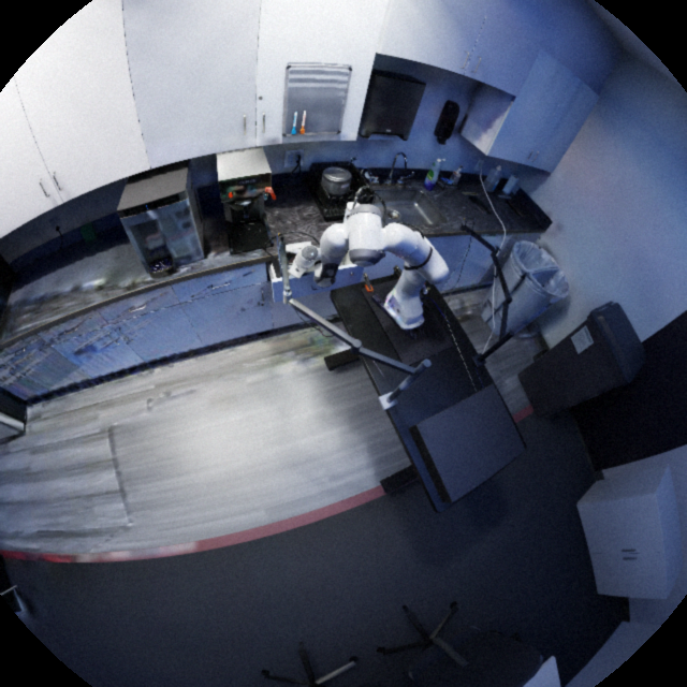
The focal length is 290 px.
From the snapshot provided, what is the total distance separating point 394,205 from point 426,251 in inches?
45.65

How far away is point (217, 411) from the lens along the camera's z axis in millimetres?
1800

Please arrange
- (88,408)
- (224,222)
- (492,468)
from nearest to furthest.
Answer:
(492,468) < (224,222) < (88,408)

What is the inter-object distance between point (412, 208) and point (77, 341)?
7.975 ft

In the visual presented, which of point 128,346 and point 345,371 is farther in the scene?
point 345,371

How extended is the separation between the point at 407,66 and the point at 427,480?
214.0cm

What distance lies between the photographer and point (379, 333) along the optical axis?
4.484 ft

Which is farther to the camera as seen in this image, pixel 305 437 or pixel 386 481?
pixel 305 437

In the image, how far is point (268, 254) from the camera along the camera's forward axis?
4.495 feet

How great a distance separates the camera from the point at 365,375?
209.7 cm

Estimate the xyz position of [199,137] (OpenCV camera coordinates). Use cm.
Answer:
(-61.3, -87.3, 92.4)

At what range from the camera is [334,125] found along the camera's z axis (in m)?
1.10

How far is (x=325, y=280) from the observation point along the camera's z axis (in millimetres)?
1245

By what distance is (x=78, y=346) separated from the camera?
126.0cm

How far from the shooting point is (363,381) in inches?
81.56

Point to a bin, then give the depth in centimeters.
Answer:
(520, 265), 189.1 centimeters

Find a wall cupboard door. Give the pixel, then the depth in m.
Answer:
(302, 43), 0.697 m

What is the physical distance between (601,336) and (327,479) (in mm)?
2045

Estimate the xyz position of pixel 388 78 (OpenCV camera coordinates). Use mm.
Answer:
(220, -1306, 1018)
